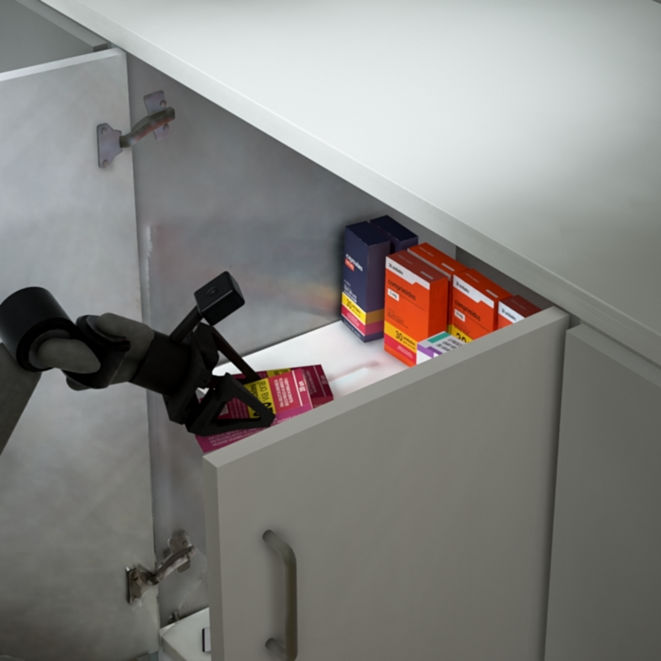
In the depth comparison of the spot at pixel (243, 302) and the spot at pixel (463, 545), the closer one is the spot at pixel (463, 545).
In the depth comparison of the orange medicine box at (428, 296) and the spot at pixel (596, 507), the closer one is the spot at pixel (596, 507).
In the depth comparison of the spot at pixel (346, 168) and the spot at pixel (469, 358), the closer one is the spot at pixel (469, 358).
Looking through the camera, the spot at pixel (641, 292) is about 1.5 m away.
The real-world distance between the orange medicine box at (428, 296) and the spot at pixel (596, 507) is approximately 0.6 m.
The spot at pixel (426, 551) has a depth from the camera of 1.5 m.
